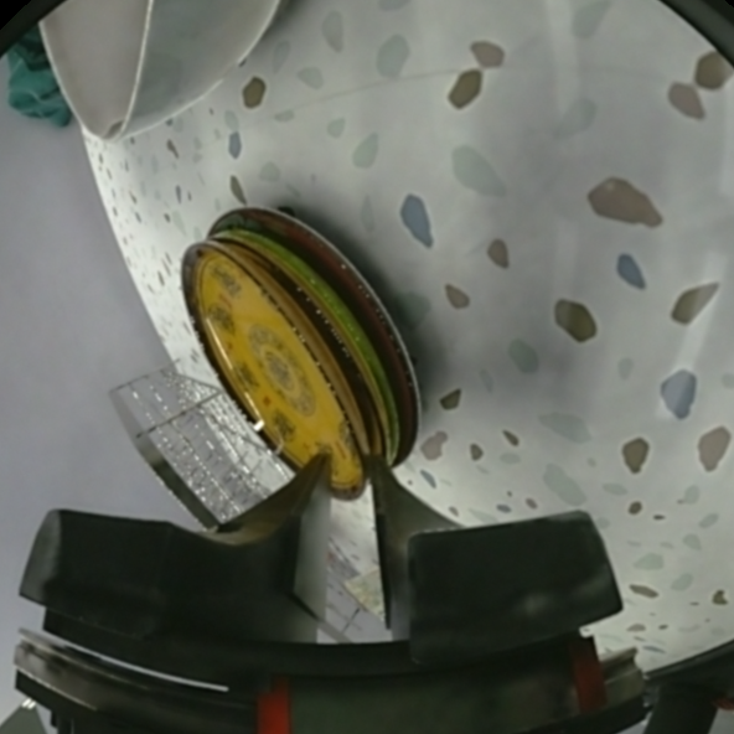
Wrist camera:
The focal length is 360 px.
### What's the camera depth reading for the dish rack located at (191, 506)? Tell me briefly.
Around 23 cm.

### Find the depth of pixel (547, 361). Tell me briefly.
11 cm or so.

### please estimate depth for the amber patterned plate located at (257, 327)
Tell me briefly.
Estimated at 17 cm.

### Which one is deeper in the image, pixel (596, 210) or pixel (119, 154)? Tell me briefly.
The farther one is pixel (119, 154).

